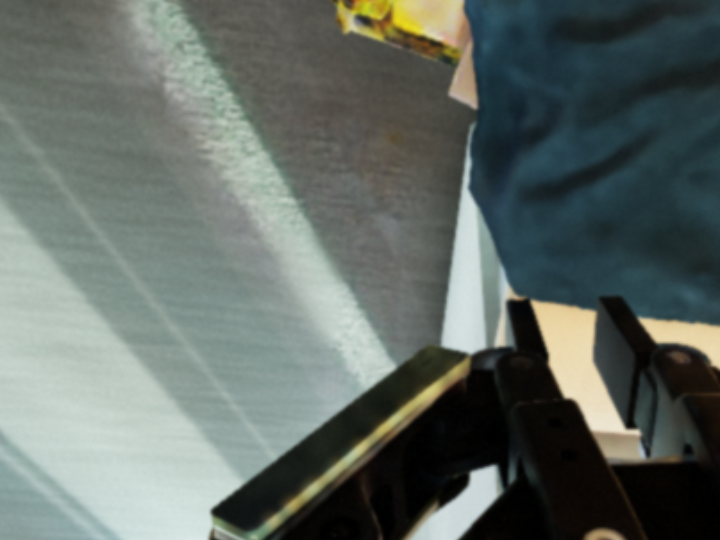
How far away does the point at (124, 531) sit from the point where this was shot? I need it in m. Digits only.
1.622
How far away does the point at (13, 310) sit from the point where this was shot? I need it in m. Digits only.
1.299
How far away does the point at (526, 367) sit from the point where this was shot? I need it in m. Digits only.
0.119
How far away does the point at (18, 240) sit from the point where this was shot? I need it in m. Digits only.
1.217
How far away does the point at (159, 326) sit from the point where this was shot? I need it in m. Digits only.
1.273
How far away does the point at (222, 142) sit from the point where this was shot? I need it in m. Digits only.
1.063
